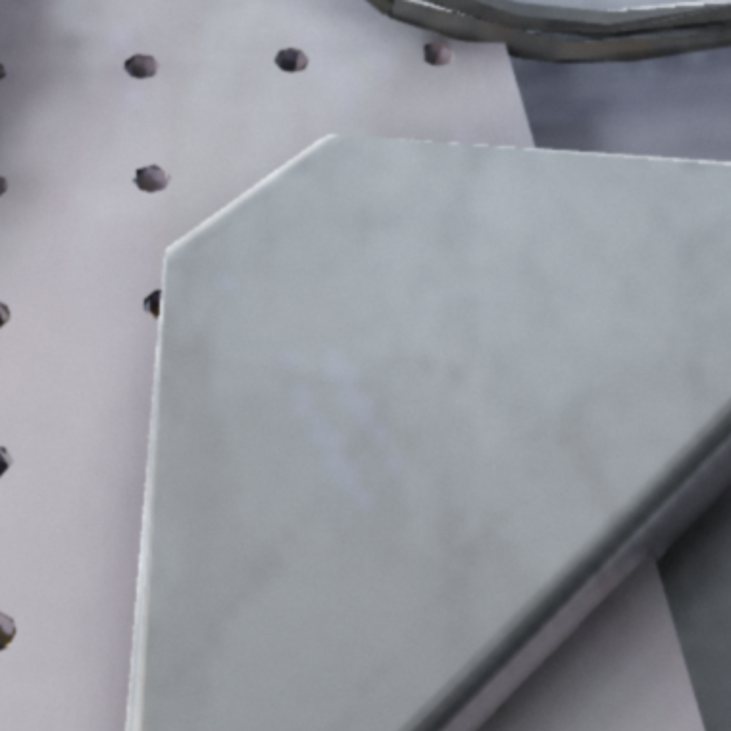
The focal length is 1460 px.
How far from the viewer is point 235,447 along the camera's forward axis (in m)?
0.17

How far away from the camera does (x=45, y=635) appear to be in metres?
0.18

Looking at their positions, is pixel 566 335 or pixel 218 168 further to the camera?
pixel 218 168

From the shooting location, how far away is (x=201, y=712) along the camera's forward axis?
6.15 inches

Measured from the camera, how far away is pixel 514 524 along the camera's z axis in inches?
6.77

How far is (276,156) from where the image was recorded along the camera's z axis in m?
0.24

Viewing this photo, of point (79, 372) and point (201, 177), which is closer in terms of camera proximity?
point (79, 372)

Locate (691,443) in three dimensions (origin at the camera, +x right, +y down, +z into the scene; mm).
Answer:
(40, 10, 180)

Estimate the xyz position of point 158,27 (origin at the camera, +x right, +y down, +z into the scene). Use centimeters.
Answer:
(-3.6, -5.8, 25.1)

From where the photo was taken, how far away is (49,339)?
0.694 ft

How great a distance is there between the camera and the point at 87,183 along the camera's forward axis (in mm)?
229

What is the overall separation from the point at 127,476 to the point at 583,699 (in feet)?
0.22

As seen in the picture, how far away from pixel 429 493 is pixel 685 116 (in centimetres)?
12.4

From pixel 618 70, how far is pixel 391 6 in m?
0.05

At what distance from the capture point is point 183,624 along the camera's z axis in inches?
6.36

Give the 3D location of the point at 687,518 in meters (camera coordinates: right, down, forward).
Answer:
(0.046, 0.022, 0.208)

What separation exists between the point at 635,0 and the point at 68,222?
126 millimetres

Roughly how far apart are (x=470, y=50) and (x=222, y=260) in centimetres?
8.5

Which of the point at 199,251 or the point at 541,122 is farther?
the point at 541,122

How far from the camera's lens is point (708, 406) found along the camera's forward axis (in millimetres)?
184

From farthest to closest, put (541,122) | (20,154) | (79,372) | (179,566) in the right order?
(541,122), (20,154), (79,372), (179,566)

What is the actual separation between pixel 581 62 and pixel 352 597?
0.13 metres

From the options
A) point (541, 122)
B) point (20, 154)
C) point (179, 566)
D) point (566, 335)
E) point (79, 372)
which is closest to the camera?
point (179, 566)
